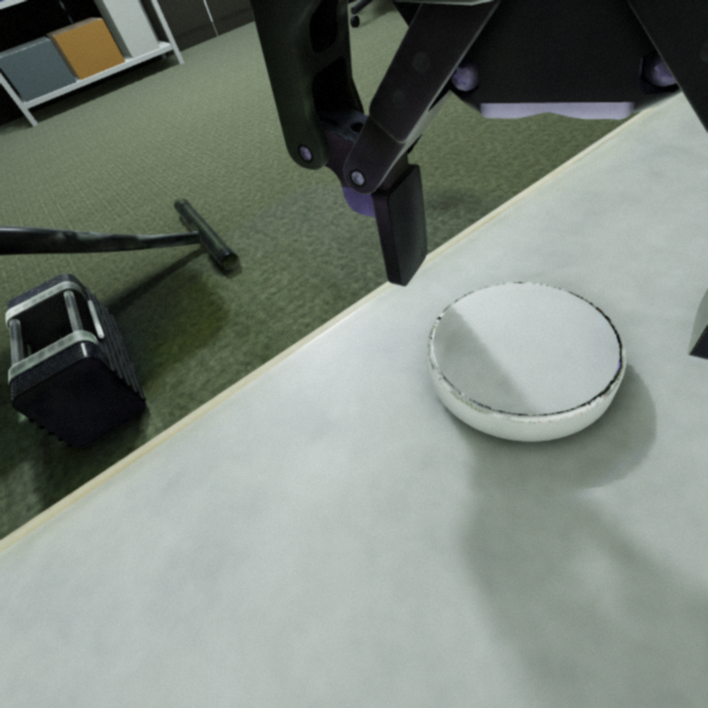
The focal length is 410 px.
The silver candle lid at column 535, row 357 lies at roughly 13.5 cm from the camera.
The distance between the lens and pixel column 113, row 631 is 12.1 cm.
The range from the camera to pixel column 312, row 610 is 11.4 cm.
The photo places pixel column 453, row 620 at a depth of 10.5 cm.
